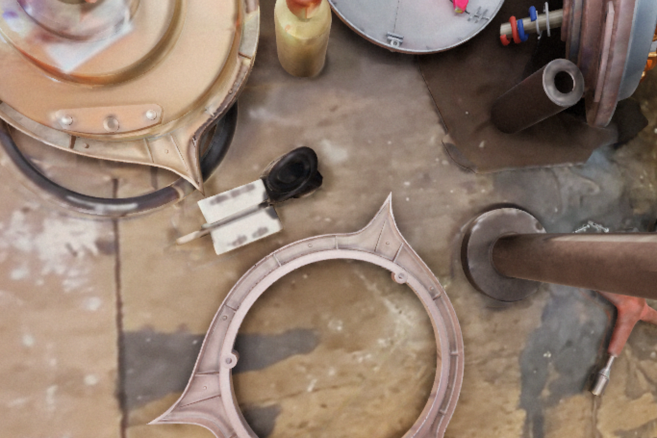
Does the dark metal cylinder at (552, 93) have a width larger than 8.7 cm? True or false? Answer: False.
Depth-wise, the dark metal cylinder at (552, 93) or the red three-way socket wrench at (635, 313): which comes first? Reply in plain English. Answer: I'd say the dark metal cylinder.
